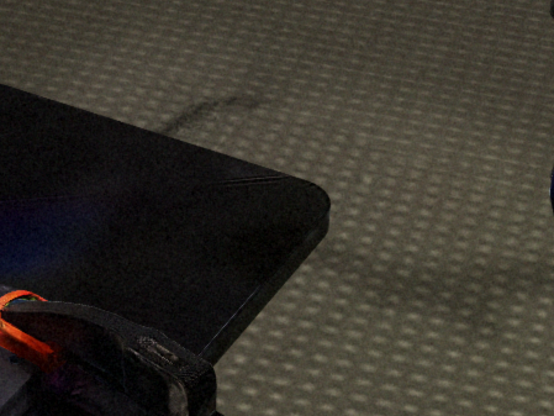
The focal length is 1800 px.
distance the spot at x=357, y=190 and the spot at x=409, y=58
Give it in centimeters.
34 cm
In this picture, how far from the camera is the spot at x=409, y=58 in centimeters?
247 cm
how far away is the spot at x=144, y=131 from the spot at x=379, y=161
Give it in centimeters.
137 cm
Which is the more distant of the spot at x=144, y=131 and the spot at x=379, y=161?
The spot at x=379, y=161
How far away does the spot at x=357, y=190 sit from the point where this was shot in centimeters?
220 cm
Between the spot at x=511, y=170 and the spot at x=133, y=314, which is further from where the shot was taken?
The spot at x=511, y=170
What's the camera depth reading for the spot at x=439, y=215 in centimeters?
216 cm
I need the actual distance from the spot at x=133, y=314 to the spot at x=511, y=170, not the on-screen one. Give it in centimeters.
152 cm
